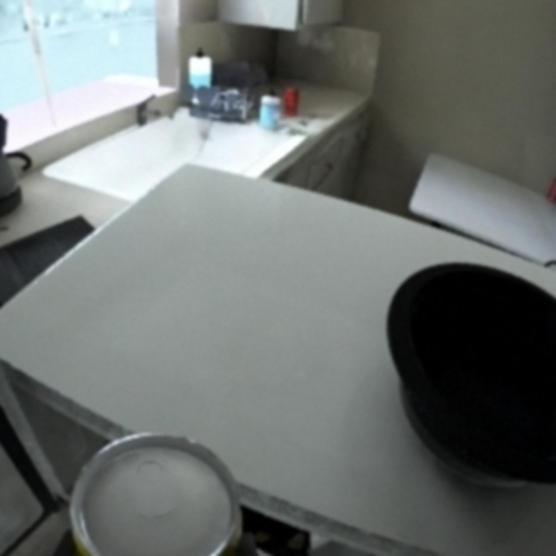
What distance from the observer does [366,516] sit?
21.5 cm

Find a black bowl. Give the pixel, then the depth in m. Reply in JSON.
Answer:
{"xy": [534, 399], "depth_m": 0.291}

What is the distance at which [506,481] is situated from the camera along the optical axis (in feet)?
0.708

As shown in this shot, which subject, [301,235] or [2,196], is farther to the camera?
[2,196]

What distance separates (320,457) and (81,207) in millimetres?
963

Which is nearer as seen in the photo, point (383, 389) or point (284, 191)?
point (383, 389)

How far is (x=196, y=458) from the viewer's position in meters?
0.144

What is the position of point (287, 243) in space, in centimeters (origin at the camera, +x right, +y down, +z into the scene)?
(0.9, -3.1, 40.8)

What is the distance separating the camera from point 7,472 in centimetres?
32.6

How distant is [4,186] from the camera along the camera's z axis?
89.5cm

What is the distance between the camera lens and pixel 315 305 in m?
0.346

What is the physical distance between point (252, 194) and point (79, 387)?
0.963 ft

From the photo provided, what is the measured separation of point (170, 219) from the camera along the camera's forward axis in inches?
16.53

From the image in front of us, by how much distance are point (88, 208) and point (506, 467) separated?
1.037m

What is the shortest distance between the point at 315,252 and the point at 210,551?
0.310m

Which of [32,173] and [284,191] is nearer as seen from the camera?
[284,191]

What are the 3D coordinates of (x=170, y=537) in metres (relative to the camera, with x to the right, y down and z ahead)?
(-0.030, 0.081, 0.118)

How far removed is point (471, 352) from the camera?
0.323m
